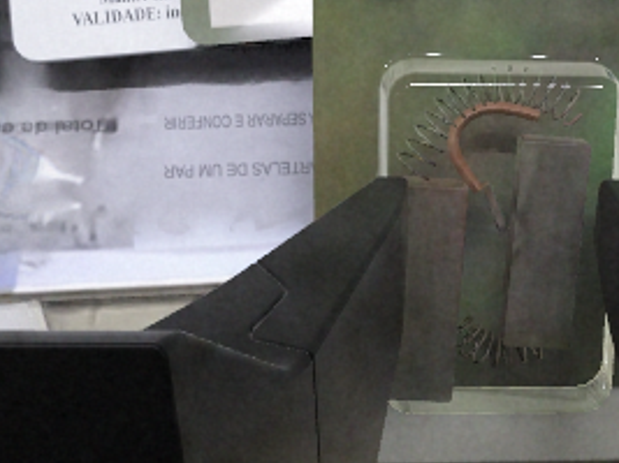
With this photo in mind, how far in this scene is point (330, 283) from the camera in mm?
71

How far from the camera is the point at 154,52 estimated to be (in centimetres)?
14.5

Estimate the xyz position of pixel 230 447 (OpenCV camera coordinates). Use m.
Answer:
(-0.004, 0.011, 0.045)

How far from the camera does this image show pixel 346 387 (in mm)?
72

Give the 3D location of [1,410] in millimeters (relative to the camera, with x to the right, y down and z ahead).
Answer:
(-13, 8, 39)

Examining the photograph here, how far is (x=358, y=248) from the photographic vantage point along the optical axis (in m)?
0.079

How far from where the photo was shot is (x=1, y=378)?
0.038 meters

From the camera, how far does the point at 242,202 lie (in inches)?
6.09

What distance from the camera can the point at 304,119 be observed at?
15.3 centimetres

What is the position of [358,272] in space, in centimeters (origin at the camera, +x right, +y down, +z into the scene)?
(0.5, 0.4, 7.4)

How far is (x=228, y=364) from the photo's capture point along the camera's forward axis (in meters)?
0.043

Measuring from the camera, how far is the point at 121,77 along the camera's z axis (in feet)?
0.517
